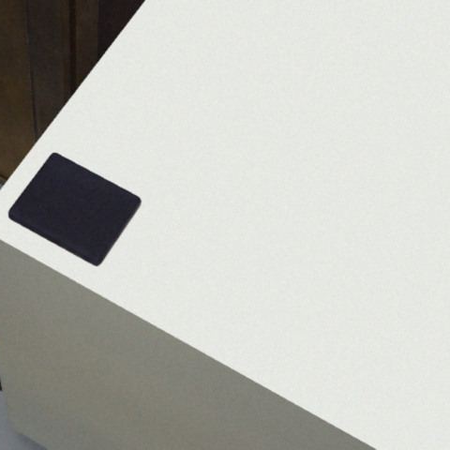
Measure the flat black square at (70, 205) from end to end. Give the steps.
Actual size: about 7.4 cm
Edge pixels: (29, 182), (121, 234)
Size in the image = sqrt((121 - 29)^2 + (234 - 182)^2) = 106 px
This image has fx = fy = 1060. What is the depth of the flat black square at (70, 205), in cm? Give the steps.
Distance = focal length * actual size / size in the image = 1060 * 7.4 / 106 = 74.0 cm
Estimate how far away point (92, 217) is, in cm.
72.1
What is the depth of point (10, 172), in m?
1.239
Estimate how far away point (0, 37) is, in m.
1.014
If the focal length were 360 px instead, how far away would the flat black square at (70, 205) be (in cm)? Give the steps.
Distance = focal length * actual size / size in the image = 360 * 7.4 / 106 = 25.1 cm
